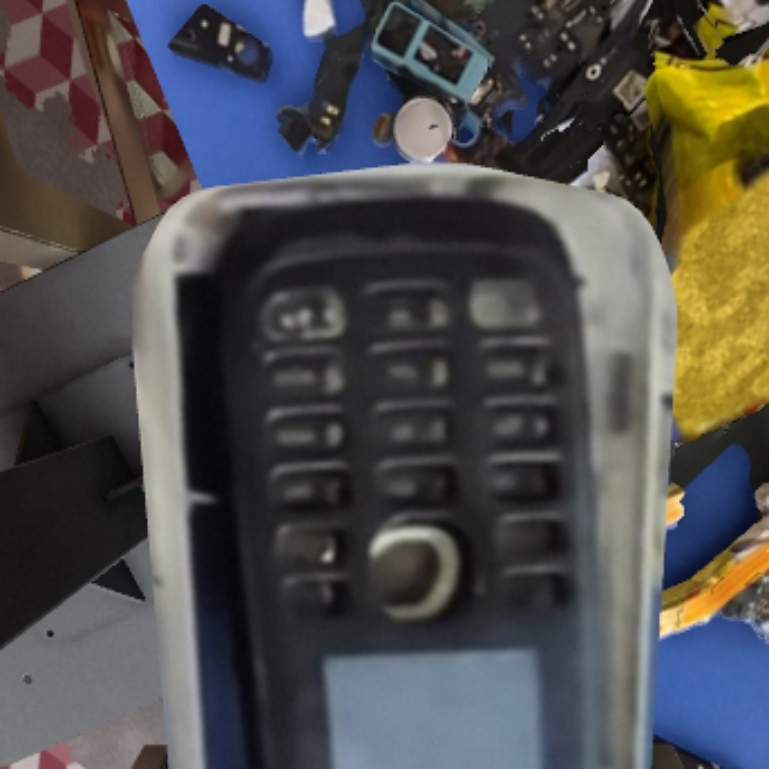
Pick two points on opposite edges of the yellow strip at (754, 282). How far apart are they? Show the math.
Actual size ~ 8.5 cm
Edges: (737, 65), (764, 406)
Apparent size = sqrt((764 - 737)**2 + (406 - 65)**2) = 342 px
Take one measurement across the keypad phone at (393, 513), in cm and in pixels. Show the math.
Actual size ~ 6.6 cm
Edges: (147, 513), (665, 513)
Apparent size = 665 - 147 = 518 px
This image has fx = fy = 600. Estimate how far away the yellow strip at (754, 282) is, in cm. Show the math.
Depth = focal length * actual size / apparent size = 600 * 8.5 / 342 = 14.9 cm
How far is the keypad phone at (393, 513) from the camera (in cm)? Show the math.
Depth = focal length * actual size / apparent size = 600 * 6.6 / 518 = 7.6 cm
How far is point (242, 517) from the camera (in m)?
0.077
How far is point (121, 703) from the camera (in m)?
0.722
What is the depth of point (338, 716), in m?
0.081
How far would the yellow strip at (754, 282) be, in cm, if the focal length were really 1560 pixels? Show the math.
Depth = focal length * actual size / apparent size = 1560 * 8.5 / 342 = 38.8 cm
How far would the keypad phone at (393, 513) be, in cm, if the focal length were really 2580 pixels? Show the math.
Depth = focal length * actual size / apparent size = 2580 * 6.6 / 518 = 32.9 cm
